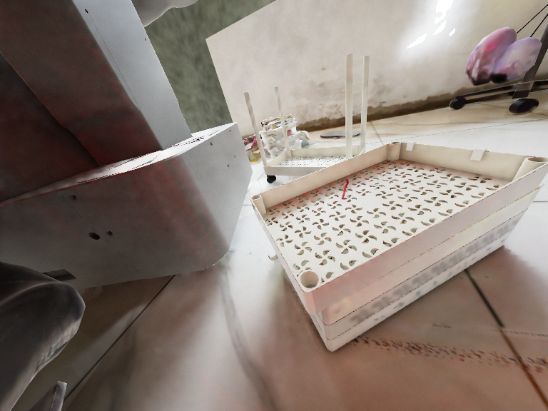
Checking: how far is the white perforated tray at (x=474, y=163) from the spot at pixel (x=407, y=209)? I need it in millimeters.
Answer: 140
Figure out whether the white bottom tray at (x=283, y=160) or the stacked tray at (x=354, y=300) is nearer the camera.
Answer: stacked tray
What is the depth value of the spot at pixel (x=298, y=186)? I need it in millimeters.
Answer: 307
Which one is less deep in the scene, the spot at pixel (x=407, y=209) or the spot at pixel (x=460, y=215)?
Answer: spot at pixel (x=460, y=215)
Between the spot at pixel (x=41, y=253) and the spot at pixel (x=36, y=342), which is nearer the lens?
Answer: spot at pixel (x=36, y=342)
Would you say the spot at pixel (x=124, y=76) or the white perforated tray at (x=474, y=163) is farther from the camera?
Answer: spot at pixel (x=124, y=76)
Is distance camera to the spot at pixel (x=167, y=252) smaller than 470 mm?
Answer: yes
